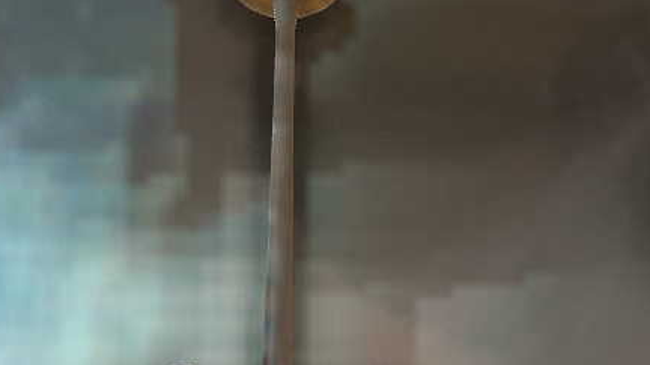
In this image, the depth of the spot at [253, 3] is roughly 16.4 centimetres.
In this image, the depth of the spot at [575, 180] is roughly 15.1 centimetres.
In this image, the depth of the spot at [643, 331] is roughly 12.8 centimetres.
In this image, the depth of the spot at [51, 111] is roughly 15.2 centimetres.
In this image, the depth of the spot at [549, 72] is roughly 17.3 centimetres.
